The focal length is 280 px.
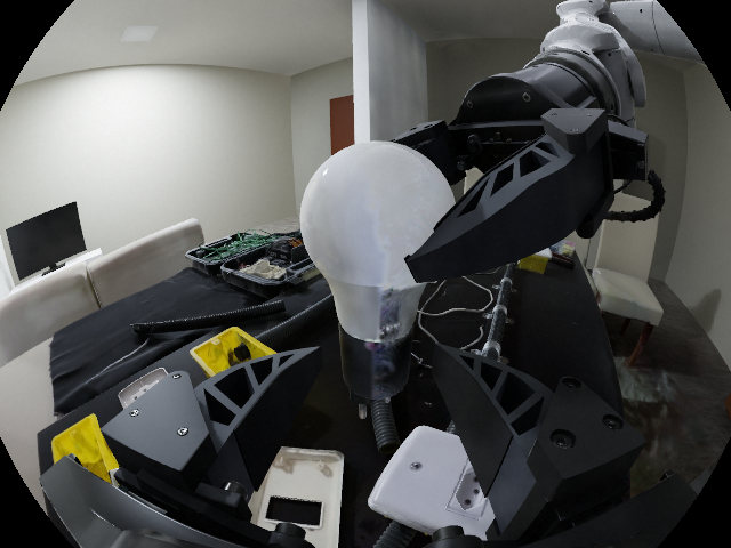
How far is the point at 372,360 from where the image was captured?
0.361 ft

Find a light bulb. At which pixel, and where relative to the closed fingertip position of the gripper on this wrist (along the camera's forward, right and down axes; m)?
[343,207], offset (-0.043, -0.011, -0.057)

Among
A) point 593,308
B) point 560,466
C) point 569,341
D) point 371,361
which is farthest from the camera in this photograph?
point 593,308

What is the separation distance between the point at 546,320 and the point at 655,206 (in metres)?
0.349

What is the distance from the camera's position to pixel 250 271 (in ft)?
1.830

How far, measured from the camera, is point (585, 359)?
0.283 metres

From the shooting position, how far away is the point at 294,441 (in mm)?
217

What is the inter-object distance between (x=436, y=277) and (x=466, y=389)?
0.127ft

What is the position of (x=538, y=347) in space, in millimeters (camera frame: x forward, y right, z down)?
(322, 240, 102)

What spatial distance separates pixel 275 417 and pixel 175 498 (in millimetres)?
47

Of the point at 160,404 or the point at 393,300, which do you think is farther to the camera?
the point at 393,300

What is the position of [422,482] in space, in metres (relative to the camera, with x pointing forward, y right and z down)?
(0.137, 0.036, 0.132)

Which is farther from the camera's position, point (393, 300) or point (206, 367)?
point (206, 367)

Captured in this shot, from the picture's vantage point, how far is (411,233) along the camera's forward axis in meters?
0.077

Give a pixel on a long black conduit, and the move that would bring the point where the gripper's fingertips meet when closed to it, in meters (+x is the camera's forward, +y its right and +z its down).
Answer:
[238, 315], offset (0.270, -0.201, 0.026)

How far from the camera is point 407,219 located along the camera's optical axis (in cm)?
7.5

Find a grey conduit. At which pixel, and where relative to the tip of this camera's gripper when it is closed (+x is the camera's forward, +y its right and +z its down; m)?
(275,335), offset (0.224, -0.123, 0.043)

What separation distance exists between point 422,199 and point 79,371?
0.564m

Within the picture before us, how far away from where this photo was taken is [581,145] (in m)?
0.057

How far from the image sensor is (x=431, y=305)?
444mm
